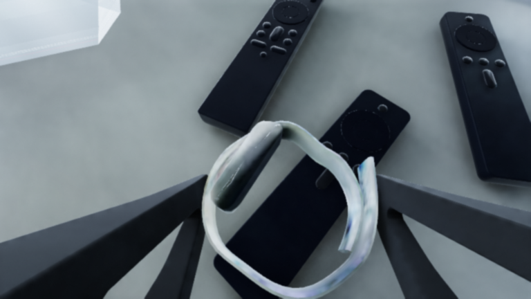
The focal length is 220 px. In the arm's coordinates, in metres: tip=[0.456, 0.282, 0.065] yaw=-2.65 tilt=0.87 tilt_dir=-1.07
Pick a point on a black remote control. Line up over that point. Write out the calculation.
Black remote control: at (483, 78)
Where the gripper would land: (284, 202)
Error right in the image ≈ 0.147 m
Error up in the image ≈ 0.088 m
Image right, in the arm's axes = (cos(yaw), sin(yaw)) = (cos(-2.65), sin(-2.65)) = (-0.882, -0.472)
Image up, in the arm's axes = (-sin(yaw), cos(yaw)) = (0.472, -0.882)
Move = error right × image right + error up × image up = 0.147 × (-0.882, -0.472) + 0.088 × (0.472, -0.882) = (-0.088, -0.147) m
Target = tip + move = (0.456, 0.282) + (-0.088, -0.147) = (0.368, 0.135) m
Length of the move = √((-0.088)² + (-0.147)²) = 0.171 m
Lined up before the move (within 0.02 m)? 0.171 ≥ 0.02, so no
